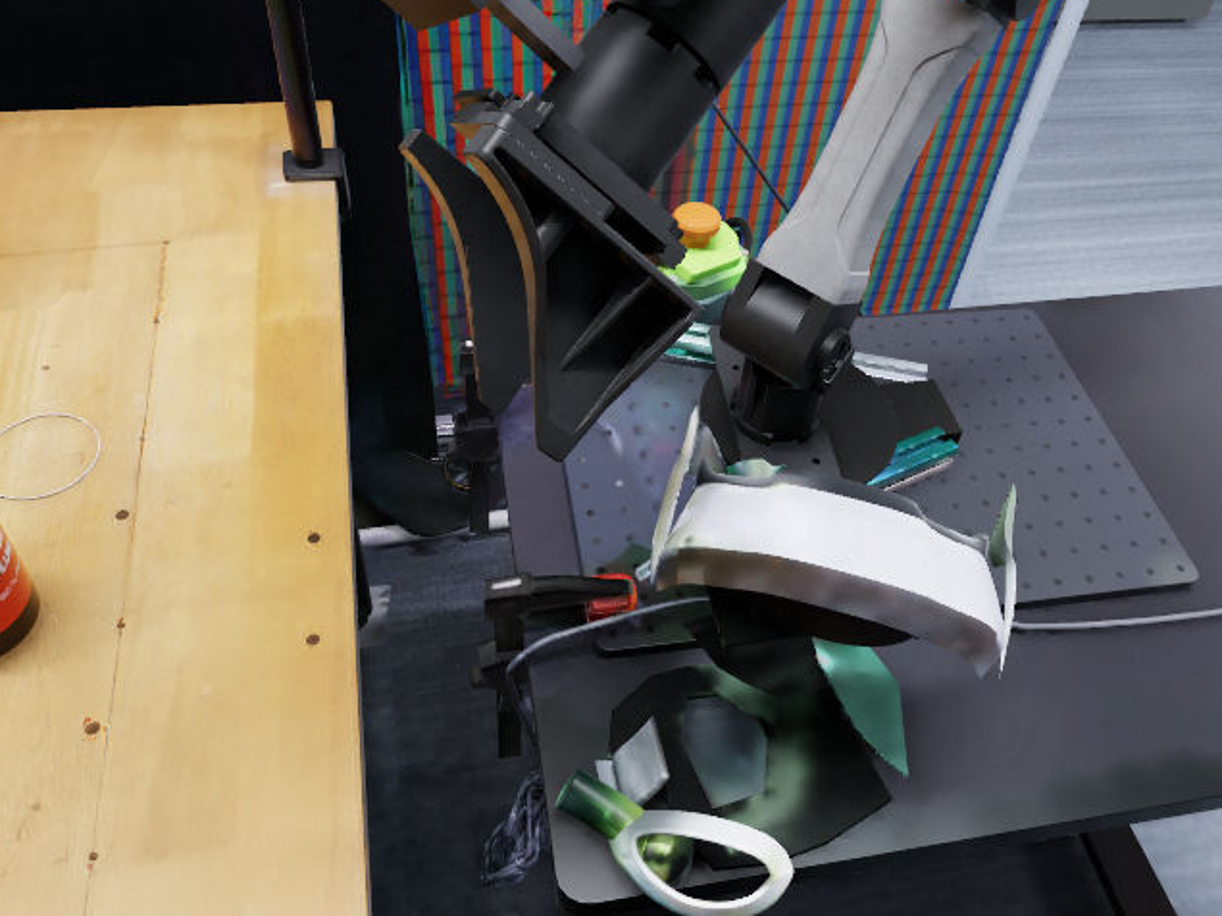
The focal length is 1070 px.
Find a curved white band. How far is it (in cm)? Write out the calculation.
Pixel: (816, 532)
Opposite edges: (650, 553), (1008, 642)
Span in pixels = sqrt((1008 - 650)^2 + (642 - 553)^2) = 369 px
Physical span: about 18.1 cm
Depth = focal length * physical span / span in pixels = 1070 * 18.1 / 369 = 52.5 cm
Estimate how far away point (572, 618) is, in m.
0.734
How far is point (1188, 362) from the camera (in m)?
0.984
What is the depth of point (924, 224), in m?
1.801
